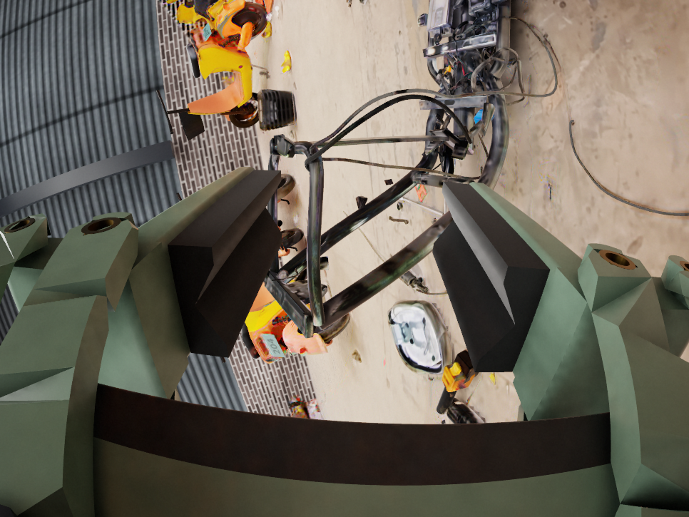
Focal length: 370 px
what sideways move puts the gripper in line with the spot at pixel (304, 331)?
I'd say 8 cm to the left.
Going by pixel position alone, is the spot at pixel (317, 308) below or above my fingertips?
In the picture, the spot at pixel (317, 308) is below the fingertips.
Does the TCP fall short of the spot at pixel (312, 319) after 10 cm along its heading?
Yes
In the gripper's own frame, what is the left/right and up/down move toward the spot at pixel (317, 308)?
The in-plane displacement from the gripper axis to the spot at pixel (317, 308) amounts to 6 cm to the left and 25 cm down.
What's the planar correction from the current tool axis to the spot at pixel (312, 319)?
Move the gripper 7 cm to the left and 27 cm down.
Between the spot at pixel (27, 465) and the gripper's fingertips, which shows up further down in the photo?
In the photo, the spot at pixel (27, 465) appears further down.
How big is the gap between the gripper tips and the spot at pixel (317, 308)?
Around 41 cm, I'd say.
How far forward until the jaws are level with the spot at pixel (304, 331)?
Still 32 cm.
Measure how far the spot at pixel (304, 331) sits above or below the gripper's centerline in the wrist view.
You need 29 cm down.
